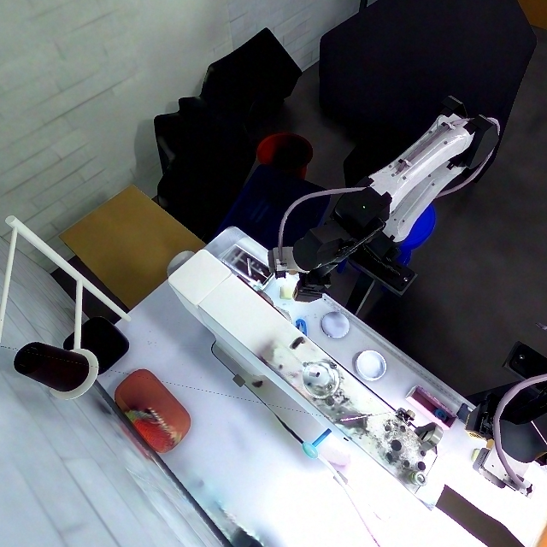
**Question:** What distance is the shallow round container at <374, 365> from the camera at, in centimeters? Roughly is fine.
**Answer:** 77

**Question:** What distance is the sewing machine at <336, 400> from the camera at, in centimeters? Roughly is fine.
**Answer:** 52

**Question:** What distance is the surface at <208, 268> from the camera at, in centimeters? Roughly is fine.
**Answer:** 64

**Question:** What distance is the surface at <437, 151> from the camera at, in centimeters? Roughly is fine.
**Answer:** 53

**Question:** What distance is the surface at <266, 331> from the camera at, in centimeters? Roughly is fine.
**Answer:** 58

